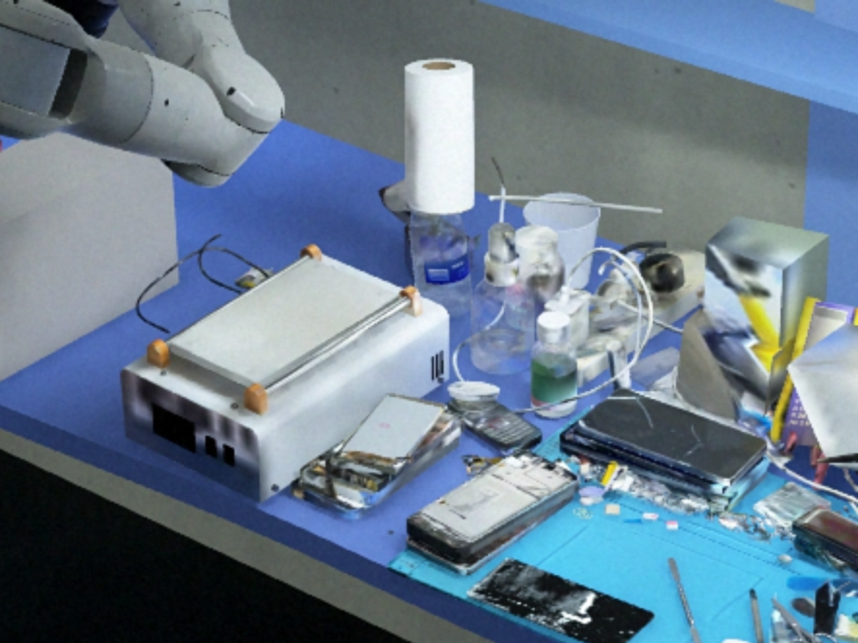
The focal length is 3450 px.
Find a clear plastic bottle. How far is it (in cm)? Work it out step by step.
Location: (500, 341)
Edge pixels: (470, 313), (534, 313)
Size in the image = 534 - 470 = 64 px
Real size ≈ 6.5 cm
Distance = focal length × real size / size in the image = 3450 × 6.5 / 64 = 350.4 cm
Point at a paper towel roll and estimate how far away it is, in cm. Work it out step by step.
Location: (427, 148)
Edge pixels: (439, 60), (439, 214)
Size in the image = 214 - 60 = 154 px
Real size ≈ 15.9 cm
Distance = focal length × real size / size in the image = 3450 × 15.9 / 154 = 356.2 cm
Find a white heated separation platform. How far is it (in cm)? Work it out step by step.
Location: (328, 353)
Edge pixels: (159, 453), (413, 286)
Size in the image = √((413 - 159)² + (453 - 286)²) = 304 px
Real size ≈ 30.6 cm
Distance = focal length × real size / size in the image = 3450 × 30.6 / 304 = 347.3 cm
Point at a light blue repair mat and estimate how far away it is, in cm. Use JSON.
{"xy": [649, 585], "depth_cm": 321.6}
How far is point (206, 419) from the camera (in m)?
3.358
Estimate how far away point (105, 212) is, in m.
3.600
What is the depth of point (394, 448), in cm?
335.0
